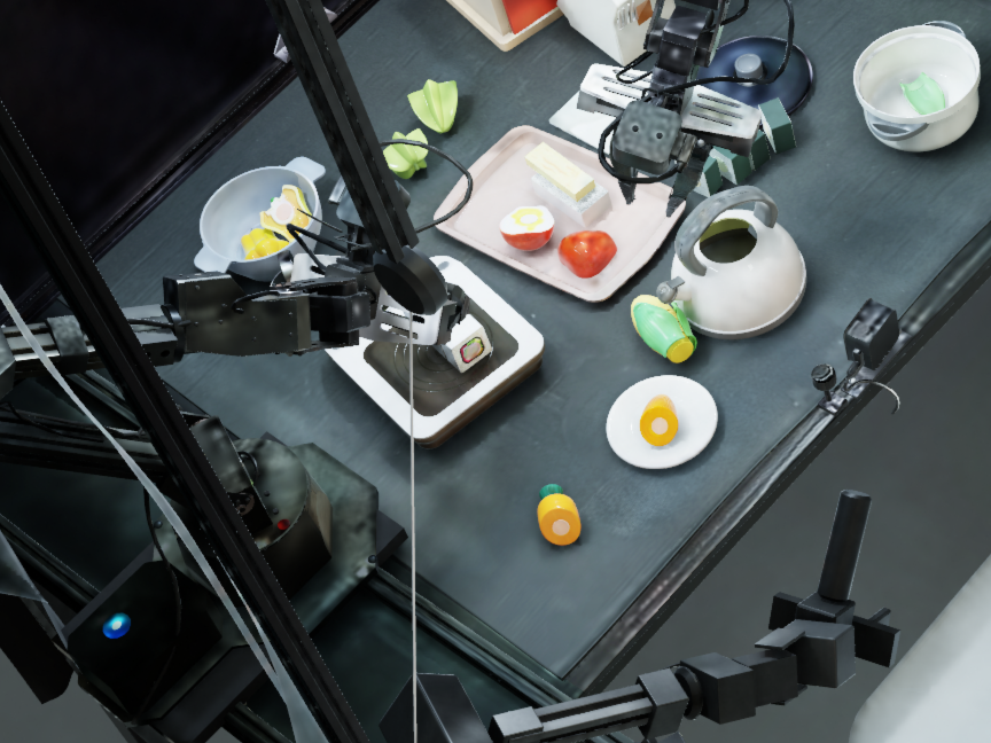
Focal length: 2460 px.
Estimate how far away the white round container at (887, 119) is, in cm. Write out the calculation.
True size ≈ 11.6 cm
Opposite edges: (862, 107), (980, 68)
Apparent size = √((980 - 862)² + (107 - 68)²) = 124 px
Distance from the camera = focal length × true size / apparent size = 2460 × 11.6 / 124 = 230.1 cm
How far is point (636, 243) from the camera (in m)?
2.316
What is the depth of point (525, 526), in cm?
215.4
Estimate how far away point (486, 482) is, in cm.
219.2
